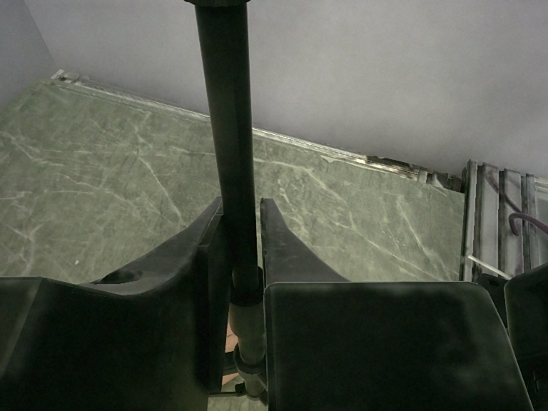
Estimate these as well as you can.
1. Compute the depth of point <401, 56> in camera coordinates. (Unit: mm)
Approx. 493 mm.
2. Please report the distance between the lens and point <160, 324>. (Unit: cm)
Approx. 6.6 cm.
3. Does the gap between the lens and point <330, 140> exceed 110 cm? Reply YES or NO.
NO.
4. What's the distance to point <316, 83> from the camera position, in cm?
Approx. 56.2 cm.
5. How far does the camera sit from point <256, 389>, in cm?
Approx. 25.0 cm.
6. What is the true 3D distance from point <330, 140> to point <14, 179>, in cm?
Approx. 46.4 cm.
